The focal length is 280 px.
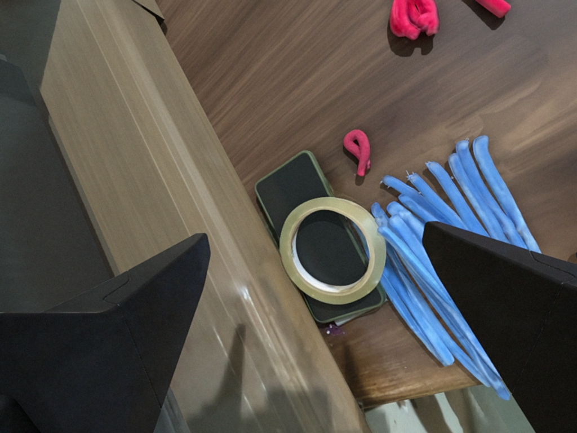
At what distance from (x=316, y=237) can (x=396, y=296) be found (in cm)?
9.1

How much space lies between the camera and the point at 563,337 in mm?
60

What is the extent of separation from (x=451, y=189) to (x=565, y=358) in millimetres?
188

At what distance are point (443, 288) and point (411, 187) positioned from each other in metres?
0.088

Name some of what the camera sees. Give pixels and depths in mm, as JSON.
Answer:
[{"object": "blue cord", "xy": [440, 206], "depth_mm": 231}, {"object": "blue pipe cleaner", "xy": [455, 167], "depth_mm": 223}]

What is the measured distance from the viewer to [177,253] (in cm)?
8.7

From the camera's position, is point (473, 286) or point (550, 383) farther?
point (473, 286)

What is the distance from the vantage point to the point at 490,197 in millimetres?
216

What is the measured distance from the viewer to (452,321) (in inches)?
9.13

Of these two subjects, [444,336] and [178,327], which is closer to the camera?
[178,327]

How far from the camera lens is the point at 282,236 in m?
0.276

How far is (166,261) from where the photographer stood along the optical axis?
0.268 feet

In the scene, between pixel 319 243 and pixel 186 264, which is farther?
pixel 319 243

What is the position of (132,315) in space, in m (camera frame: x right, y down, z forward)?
(-0.036, 0.023, 0.064)

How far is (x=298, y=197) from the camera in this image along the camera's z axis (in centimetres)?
28.0

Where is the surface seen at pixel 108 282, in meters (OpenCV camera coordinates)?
(-0.046, 0.017, 0.070)

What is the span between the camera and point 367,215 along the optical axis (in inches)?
9.44

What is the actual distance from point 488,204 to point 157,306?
0.792ft
